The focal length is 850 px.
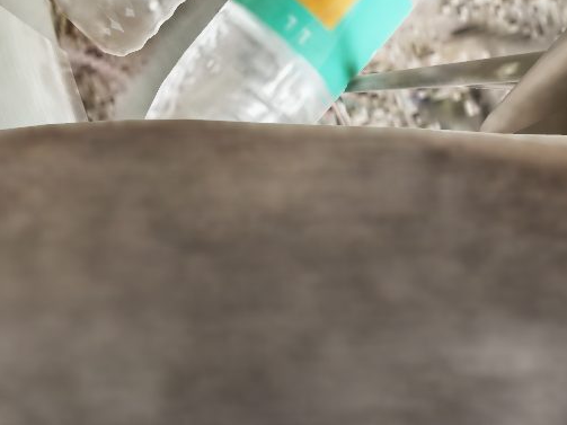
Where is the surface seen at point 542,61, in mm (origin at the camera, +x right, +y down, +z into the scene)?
(57, -33, 190)

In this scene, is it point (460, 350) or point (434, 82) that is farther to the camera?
point (434, 82)

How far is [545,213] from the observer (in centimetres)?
6.2

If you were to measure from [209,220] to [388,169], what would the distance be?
0.53 inches

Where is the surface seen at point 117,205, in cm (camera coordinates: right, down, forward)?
(-1.2, 0.0, 6.1)

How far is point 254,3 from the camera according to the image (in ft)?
1.34

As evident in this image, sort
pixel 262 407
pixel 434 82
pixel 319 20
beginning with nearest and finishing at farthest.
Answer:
1. pixel 262 407
2. pixel 434 82
3. pixel 319 20

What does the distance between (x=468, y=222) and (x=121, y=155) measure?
0.085 ft

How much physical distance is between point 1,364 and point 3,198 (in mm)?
12

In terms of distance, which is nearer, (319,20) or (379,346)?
(379,346)

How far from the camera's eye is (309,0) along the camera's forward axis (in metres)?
0.40

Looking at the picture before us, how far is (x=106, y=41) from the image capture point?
41.5 cm

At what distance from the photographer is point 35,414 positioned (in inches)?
2.38

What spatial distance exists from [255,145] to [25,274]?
1.9 cm

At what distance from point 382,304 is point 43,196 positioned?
0.085 feet

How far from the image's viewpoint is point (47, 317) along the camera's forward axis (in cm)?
6.0

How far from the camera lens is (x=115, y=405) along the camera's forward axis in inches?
2.35

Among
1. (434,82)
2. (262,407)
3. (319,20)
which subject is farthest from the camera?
(319,20)

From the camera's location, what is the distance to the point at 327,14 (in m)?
0.41

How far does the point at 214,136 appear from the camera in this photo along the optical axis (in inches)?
2.49

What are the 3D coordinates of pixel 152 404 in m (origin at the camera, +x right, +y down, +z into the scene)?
(-0.009, 0.014, 0.059)
